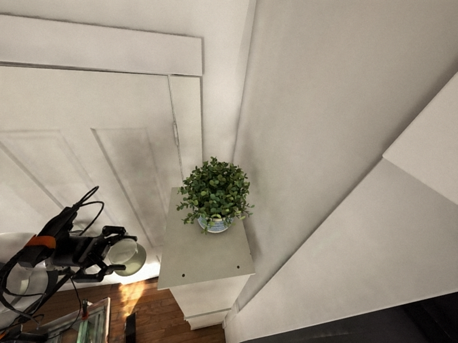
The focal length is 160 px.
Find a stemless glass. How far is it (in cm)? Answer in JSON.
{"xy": [130, 251], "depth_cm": 51.1}
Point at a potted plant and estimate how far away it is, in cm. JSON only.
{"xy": [219, 208], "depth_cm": 44.9}
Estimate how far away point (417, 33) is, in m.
0.151
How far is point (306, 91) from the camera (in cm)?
30.2
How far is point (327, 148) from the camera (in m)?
0.260
